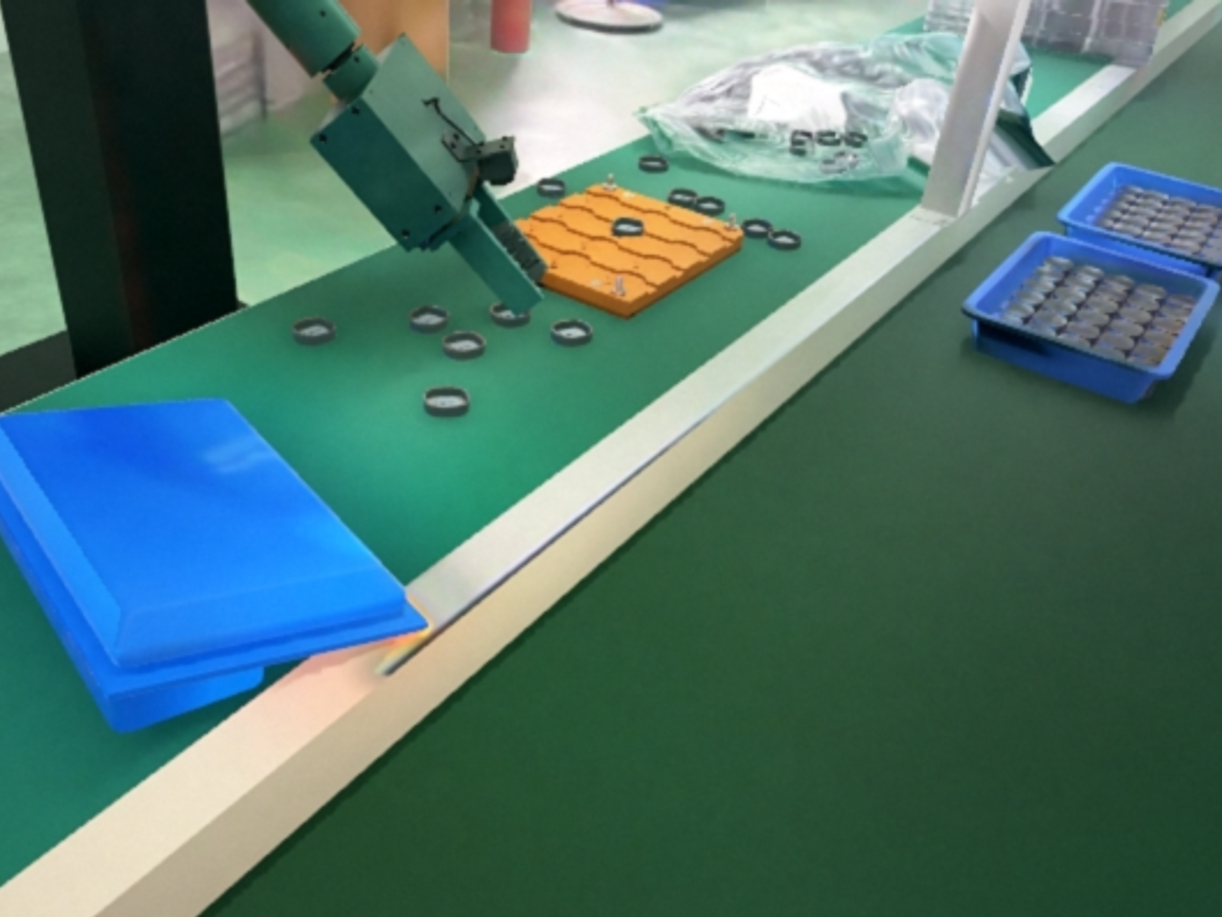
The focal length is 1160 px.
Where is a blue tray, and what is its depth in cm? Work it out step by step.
Position in the image: (204, 540)
Edge pixels: (46, 614), (294, 472)
Size in the image = √((294 − 46)² + (614 − 472)²) = 286 px
Physical size ≈ 14.2 cm
Distance from the camera = focal length × physical size ÷ size in the image = 1160 × 14.2 ÷ 286 = 57.6 cm
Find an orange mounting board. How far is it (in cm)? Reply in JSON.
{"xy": [702, 246], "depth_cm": 93.3}
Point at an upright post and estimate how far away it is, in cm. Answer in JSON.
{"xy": [943, 191], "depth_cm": 104.4}
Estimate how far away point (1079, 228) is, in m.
1.094
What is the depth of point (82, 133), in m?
1.091
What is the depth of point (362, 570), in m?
0.542
